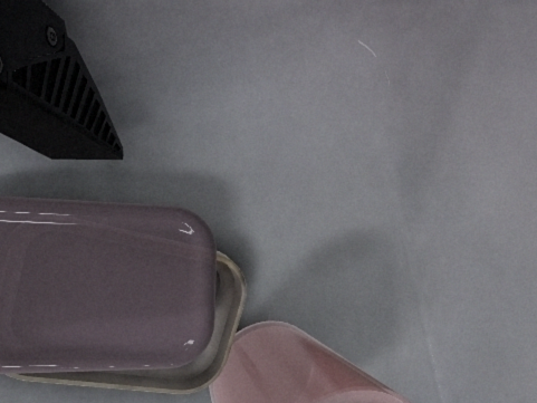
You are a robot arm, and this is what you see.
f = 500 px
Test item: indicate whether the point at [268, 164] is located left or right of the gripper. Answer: right
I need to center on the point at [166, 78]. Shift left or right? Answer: right
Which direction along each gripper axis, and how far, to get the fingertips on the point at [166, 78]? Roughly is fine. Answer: right: 0.02 metres, then up: 0.09 metres, then forward: 0.01 metres
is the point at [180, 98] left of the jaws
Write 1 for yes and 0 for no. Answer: 0
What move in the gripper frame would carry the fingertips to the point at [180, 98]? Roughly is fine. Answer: right: 0.03 metres, then up: 0.08 metres, then forward: 0.01 metres
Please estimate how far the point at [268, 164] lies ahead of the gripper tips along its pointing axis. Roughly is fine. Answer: roughly 0.05 metres
